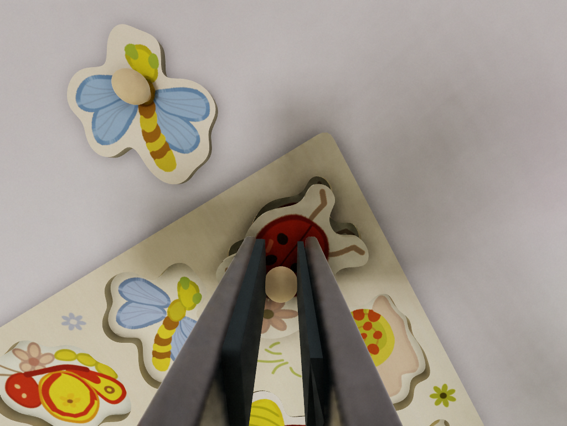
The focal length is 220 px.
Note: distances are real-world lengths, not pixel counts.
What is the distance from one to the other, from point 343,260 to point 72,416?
164 millimetres

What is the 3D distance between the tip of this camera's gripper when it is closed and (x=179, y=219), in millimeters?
51

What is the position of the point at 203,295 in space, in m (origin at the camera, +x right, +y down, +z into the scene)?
(-0.038, 0.040, 0.104)

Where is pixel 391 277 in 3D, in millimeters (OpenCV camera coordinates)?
(49, 29, 98)

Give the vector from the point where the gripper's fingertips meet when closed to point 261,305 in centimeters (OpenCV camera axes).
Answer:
(-0.6, 0.8, -1.5)

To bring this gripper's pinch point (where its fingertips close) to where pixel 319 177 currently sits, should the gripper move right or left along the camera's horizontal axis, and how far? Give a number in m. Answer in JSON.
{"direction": "right", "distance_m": 0.017}

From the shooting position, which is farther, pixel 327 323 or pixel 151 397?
pixel 151 397

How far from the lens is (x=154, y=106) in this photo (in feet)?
0.303

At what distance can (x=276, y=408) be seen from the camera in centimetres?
10.9

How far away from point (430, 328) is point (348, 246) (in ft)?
0.207

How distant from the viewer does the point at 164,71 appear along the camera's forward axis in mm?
93

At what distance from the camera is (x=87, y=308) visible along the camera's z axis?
0.335 ft

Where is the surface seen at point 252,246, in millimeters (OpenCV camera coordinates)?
(-10, 10, 68)

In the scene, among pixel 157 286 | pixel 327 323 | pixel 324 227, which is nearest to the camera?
pixel 327 323

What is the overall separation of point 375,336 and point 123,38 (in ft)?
0.567

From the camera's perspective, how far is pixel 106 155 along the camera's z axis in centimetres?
9.5

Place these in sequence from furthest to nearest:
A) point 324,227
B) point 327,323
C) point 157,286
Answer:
point 157,286
point 324,227
point 327,323

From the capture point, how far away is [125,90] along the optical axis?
0.080 metres

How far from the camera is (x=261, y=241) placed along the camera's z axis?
0.072 metres

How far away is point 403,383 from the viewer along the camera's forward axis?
11.0 centimetres

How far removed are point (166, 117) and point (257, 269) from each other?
0.080m

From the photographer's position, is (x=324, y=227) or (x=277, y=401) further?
(x=277, y=401)

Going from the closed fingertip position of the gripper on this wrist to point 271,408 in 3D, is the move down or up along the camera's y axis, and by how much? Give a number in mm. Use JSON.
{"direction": "down", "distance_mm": 79}

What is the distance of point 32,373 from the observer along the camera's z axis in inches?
4.39

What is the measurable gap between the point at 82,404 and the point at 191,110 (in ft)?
0.524

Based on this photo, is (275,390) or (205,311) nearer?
(205,311)

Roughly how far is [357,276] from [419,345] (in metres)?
0.048
